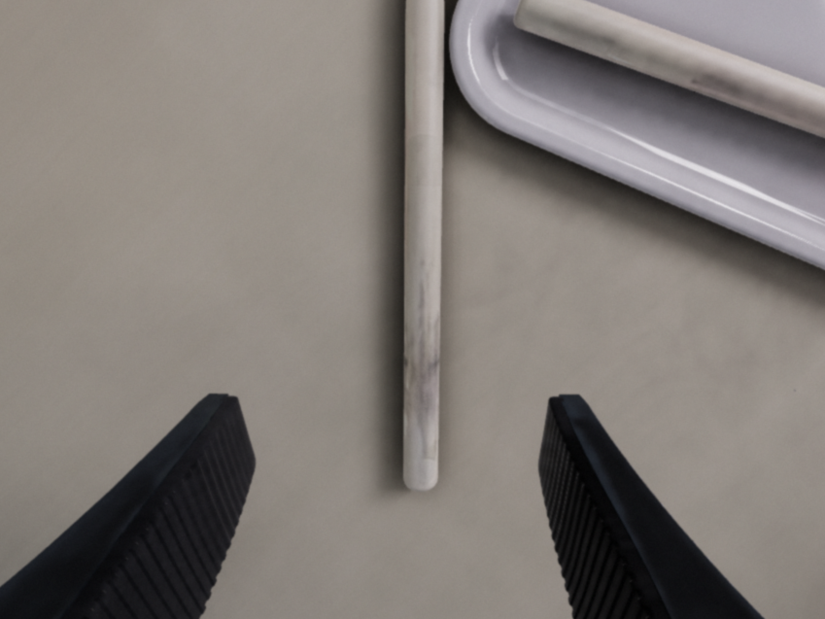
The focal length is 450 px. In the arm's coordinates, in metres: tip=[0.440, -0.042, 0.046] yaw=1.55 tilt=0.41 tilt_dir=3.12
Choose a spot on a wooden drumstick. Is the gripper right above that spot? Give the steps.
Wooden drumstick: pixel (557, 25)
Spot straight below the gripper: (411, 330)
Offset right in the image ≈ 0.050 m
Offset up in the image ≈ 0.108 m
Image right, in the arm's axes = (cos(yaw), sin(yaw)) = (cos(1.55), sin(1.55)) = (0.021, 1.000)
Image up, in the arm's axes = (-sin(yaw), cos(yaw)) = (-1.000, 0.021)
Move = offset right * image right + offset up * image up = 0.050 * (0.021, 1.000) + 0.108 * (-1.000, 0.021) = (-0.107, 0.052) m
New position = tip + move = (0.440, -0.042) + (-0.107, 0.052) = (0.333, 0.010) m
Distance to move = sqrt((-0.107)^2 + 0.052^2) = 0.119 m
Lined up (within 0.02 m)? 0.119 >= 0.02, so no
